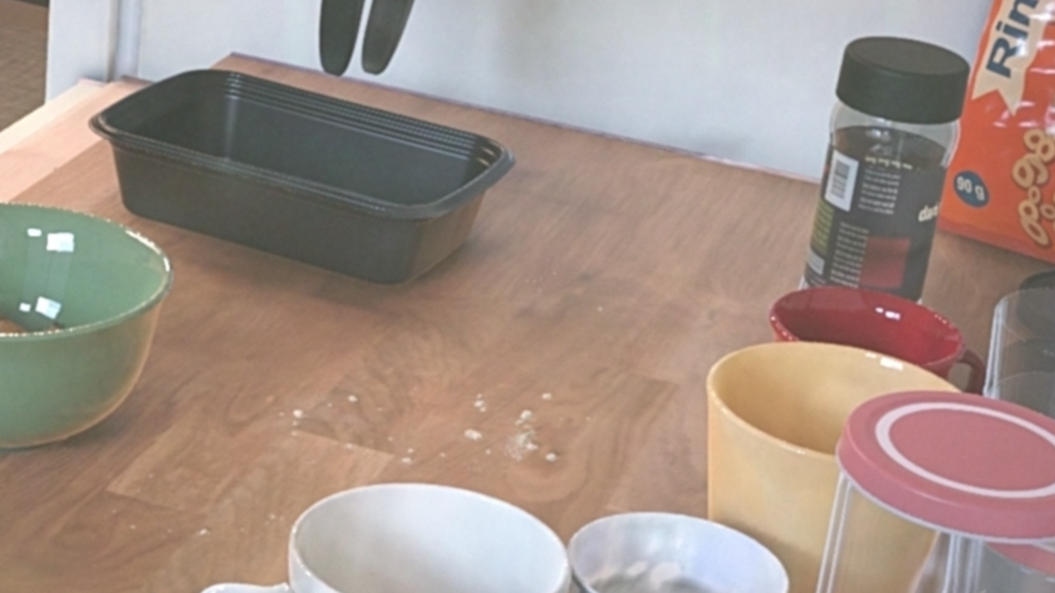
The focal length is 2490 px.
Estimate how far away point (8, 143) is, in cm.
157.8
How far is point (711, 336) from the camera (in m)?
1.337
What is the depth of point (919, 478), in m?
0.770
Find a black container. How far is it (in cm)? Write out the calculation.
Position in the image: (338, 161)
Endpoints: (87, 121), (474, 221)
Size in pixels = sqrt((474 - 87)^2 + (221 - 121)^2) = 400 px
Physical size: about 22.0 cm
Depth = focal length * physical size / size in pixels = 2490 * 22.0 / 400 = 136.9 cm
